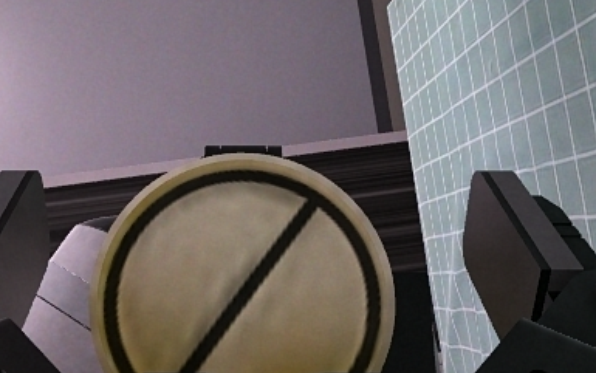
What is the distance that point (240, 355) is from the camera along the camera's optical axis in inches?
5.02

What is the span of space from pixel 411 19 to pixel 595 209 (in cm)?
46.5

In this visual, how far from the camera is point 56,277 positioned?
40.0 cm

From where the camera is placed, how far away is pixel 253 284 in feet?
0.431

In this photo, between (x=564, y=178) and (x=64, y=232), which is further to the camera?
(x=64, y=232)

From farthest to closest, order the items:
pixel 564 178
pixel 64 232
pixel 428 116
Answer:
1. pixel 64 232
2. pixel 428 116
3. pixel 564 178

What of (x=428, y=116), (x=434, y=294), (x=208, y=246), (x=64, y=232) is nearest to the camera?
(x=208, y=246)

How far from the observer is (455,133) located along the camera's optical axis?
0.892 m

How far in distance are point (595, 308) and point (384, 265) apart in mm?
34

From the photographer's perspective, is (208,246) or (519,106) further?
(519,106)

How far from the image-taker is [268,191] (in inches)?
5.42

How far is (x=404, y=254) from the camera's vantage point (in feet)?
5.574

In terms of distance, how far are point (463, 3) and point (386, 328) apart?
0.734 meters

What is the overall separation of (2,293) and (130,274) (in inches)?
0.84

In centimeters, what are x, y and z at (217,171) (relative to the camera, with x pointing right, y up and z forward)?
(-1.5, 0.3, 13.9)

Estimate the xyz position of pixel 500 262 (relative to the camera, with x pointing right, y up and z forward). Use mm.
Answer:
(36, -13, 138)

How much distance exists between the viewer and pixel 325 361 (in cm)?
12.8

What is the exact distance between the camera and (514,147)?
0.737 m

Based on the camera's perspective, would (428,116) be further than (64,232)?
No

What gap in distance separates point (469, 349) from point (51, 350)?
67.3 centimetres

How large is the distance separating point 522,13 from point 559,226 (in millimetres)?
582

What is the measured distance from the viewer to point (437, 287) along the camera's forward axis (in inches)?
41.48

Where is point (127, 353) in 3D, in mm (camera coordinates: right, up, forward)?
(-29, -28, 127)
